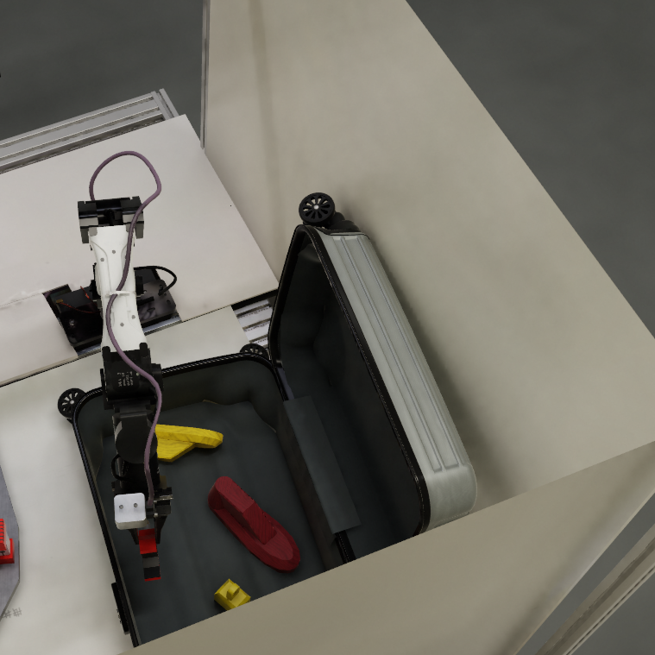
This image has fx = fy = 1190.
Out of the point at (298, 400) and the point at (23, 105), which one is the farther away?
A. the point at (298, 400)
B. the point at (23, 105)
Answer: B. the point at (23, 105)
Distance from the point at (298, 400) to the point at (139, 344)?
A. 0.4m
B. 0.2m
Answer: A. 0.4m
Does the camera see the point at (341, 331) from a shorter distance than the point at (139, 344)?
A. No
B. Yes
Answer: A. No
